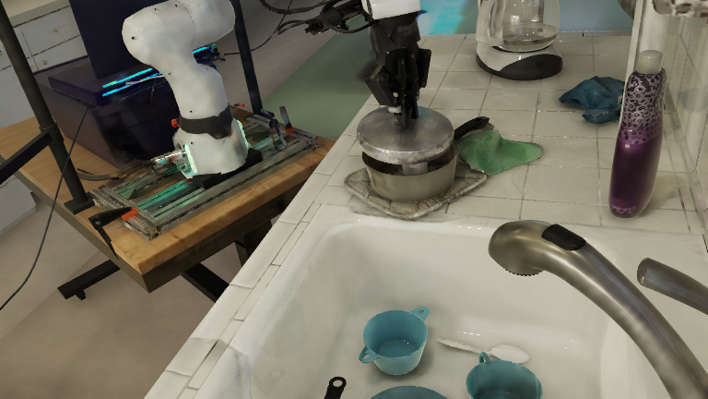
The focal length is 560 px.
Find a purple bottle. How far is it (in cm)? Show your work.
Pixel: (627, 188)
Endpoints: (626, 217), (654, 49)
Size in pixels = sqrt((654 - 626)^2 + (217 - 49)^2) = 170 px
True size: about 23.3 cm
Distance = focal length * true size / size in pixels = 560 * 23.3 / 170 = 76.8 cm
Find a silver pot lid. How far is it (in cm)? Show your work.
Pixel: (375, 136)
Endpoints: (356, 133), (453, 133)
Size in pixels = 453 - 356 = 97 px
True size: about 15.1 cm
Distance = focal length * true size / size in pixels = 560 * 15.1 / 97 = 87.2 cm
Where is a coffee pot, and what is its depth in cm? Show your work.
Pixel: (527, 17)
Endpoints: (476, 25), (559, 25)
Size in pixels = 559 - 476 = 83 px
True size: about 18.8 cm
Distance = focal length * true size / size in pixels = 560 * 18.8 / 83 = 126.8 cm
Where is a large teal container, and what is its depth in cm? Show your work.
Pixel: (390, 339)
Endpoints: (388, 373), (399, 310)
Size in pixels = sqrt((399 - 388)^2 + (373 - 310)^2) = 64 px
True size: about 10.0 cm
Distance = focal length * true size / size in pixels = 560 * 10.0 / 64 = 87.5 cm
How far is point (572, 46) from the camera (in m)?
1.434
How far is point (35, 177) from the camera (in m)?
1.562
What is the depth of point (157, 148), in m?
1.565
